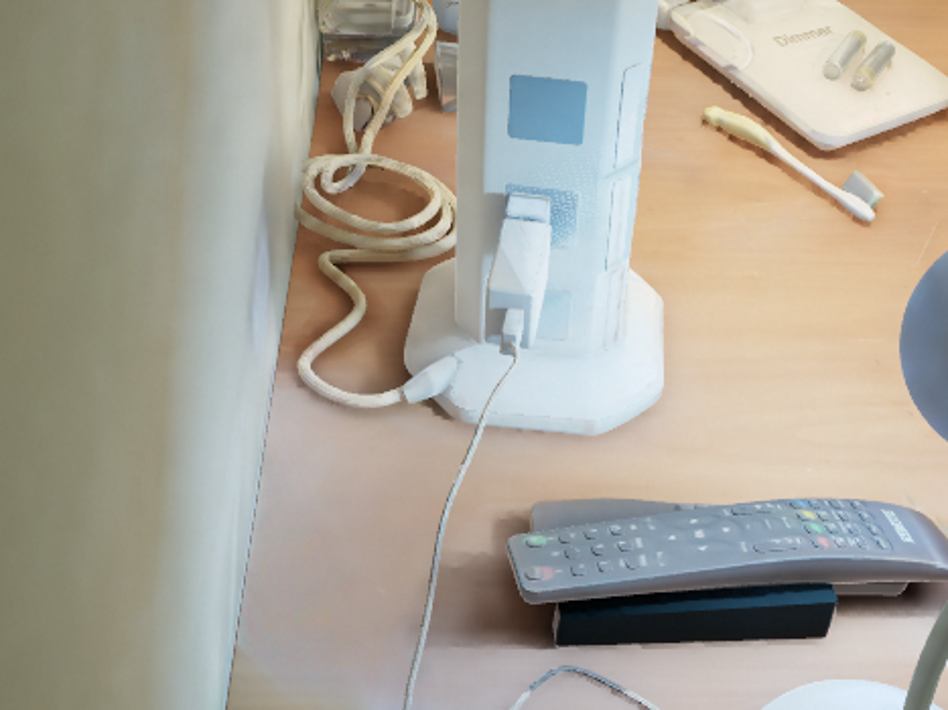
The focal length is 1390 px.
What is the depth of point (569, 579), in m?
0.616
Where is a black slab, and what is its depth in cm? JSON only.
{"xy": [810, 611], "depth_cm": 63.4}
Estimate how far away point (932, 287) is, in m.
0.506
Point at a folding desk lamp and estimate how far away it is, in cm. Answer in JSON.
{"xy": [768, 37], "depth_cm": 98.5}
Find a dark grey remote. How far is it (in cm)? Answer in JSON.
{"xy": [729, 556], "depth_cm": 62.2}
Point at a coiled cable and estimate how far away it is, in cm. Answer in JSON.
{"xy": [402, 244], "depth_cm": 82.7}
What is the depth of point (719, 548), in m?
0.628
